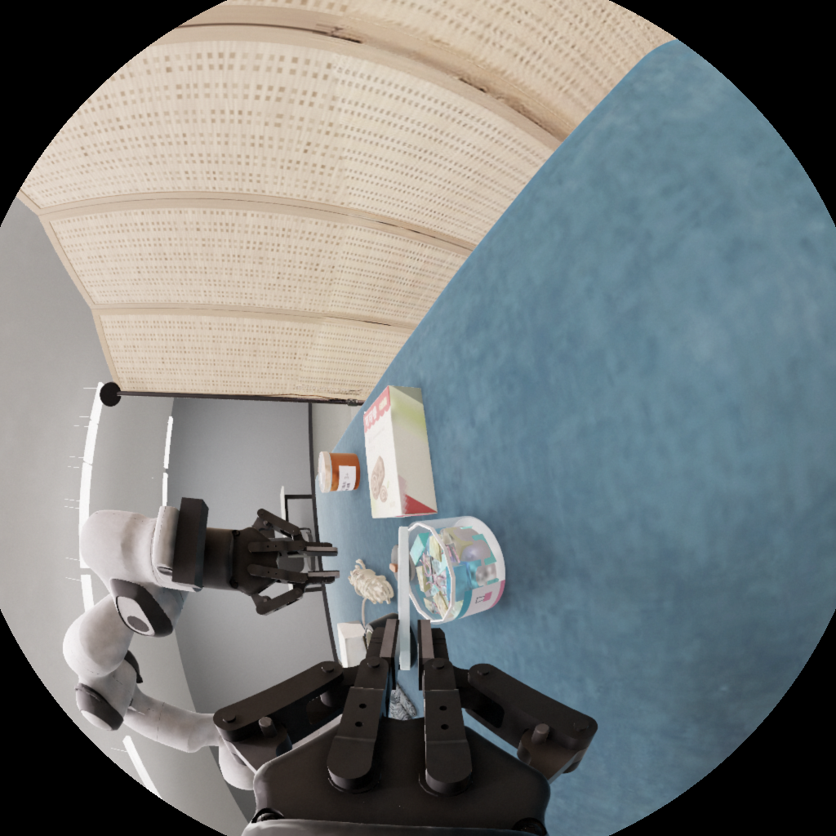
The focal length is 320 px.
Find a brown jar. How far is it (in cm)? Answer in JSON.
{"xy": [340, 482], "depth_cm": 59.6}
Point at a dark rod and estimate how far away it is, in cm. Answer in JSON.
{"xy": [108, 389], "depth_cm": 86.3}
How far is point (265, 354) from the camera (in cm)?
116.2
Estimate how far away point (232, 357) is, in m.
1.114
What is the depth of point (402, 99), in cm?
29.1
